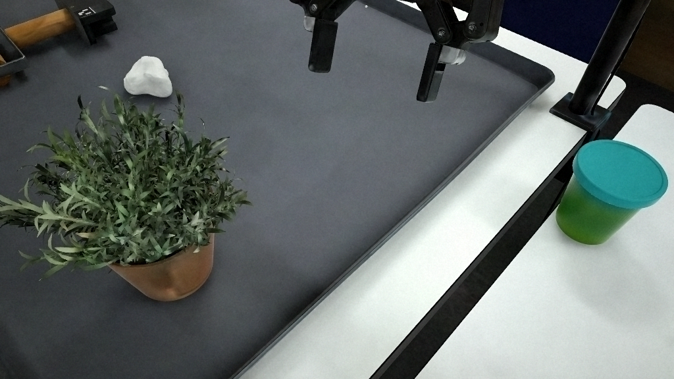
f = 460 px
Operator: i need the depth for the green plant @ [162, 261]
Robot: 31.0 cm.
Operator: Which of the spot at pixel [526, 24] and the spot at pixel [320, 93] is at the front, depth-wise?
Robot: The spot at pixel [320, 93].
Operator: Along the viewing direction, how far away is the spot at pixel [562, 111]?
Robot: 53.7 cm.
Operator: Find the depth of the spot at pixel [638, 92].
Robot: 182.8 cm.
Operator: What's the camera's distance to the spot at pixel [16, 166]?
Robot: 46.3 cm.
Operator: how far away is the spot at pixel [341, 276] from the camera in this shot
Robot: 37.3 cm.
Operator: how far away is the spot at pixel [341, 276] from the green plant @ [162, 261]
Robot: 13.8 cm.
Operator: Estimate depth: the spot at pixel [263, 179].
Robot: 46.1 cm.
